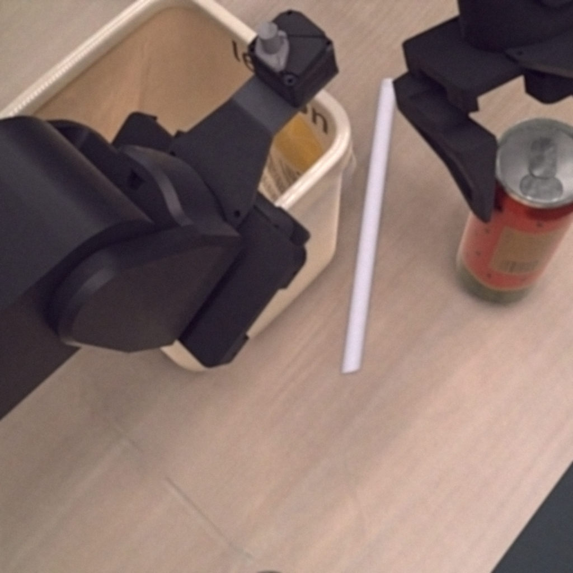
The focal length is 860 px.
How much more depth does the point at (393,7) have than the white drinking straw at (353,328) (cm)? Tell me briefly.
About 10.8 cm further away.
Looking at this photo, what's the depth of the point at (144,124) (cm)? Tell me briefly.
About 37.2 cm from the camera.
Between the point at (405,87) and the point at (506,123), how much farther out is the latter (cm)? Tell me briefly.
Roughly 19.4 cm.
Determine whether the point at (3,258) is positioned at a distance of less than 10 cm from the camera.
No
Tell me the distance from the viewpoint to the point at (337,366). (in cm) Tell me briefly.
56.8 cm.
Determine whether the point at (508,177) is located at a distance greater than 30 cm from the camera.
Yes
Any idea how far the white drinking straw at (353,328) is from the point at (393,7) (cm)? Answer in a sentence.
The distance is about 27.0 cm.
